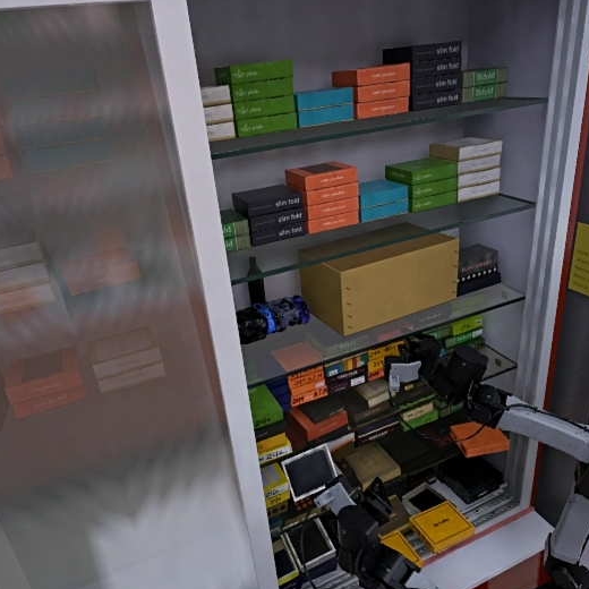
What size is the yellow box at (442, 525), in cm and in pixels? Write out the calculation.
Physical size ≈ 13.3 cm
Endpoints: (420, 536), (463, 515)
Size in the image = √((463 - 420)² + (536 - 515)²) = 48 px
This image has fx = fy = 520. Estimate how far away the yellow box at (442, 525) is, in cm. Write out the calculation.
Distance = focal length · physical size / size in the image = 520 · 13.3 / 48 = 144.1 cm
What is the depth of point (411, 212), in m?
1.148
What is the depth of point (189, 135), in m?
0.714
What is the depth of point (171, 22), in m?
0.655
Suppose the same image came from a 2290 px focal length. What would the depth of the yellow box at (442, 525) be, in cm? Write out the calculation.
Distance = focal length · physical size / size in the image = 2290 · 13.3 / 48 = 634.5 cm
